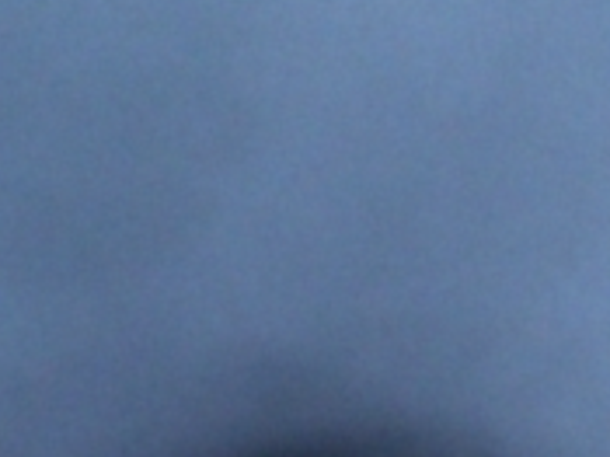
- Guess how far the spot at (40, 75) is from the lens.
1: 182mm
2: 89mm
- 2: 89mm
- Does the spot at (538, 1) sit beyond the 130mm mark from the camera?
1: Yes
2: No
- 2: No
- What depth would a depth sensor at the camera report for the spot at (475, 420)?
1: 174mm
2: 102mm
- 2: 102mm
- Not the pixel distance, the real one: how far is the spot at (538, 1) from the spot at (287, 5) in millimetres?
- 11mm
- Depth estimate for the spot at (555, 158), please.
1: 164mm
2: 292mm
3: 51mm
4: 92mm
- 4: 92mm
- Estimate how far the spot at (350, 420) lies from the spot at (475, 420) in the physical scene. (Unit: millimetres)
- 6mm
